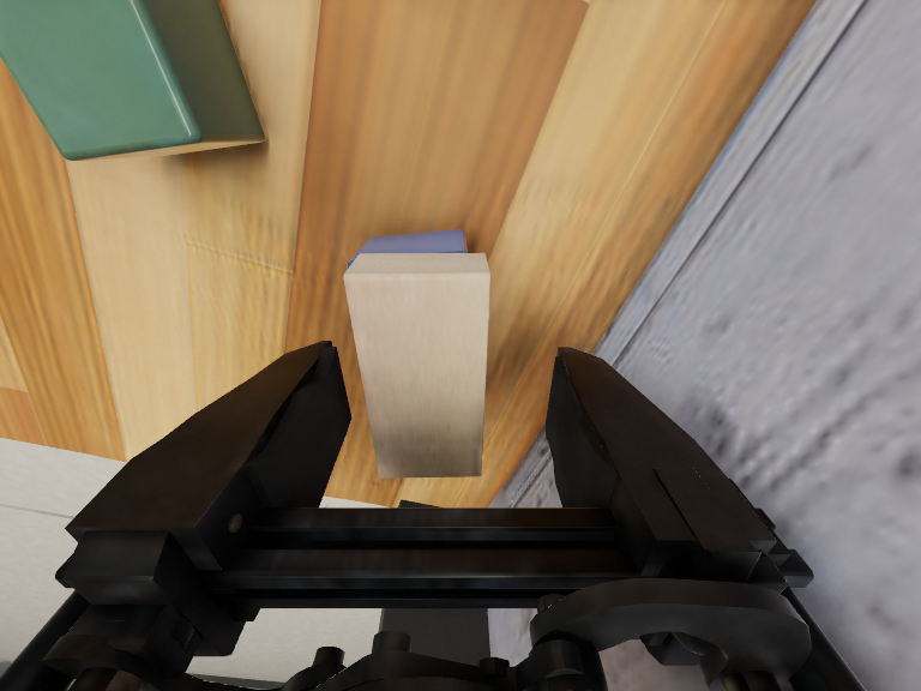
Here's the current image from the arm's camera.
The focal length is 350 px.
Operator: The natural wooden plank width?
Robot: 1.1 inches
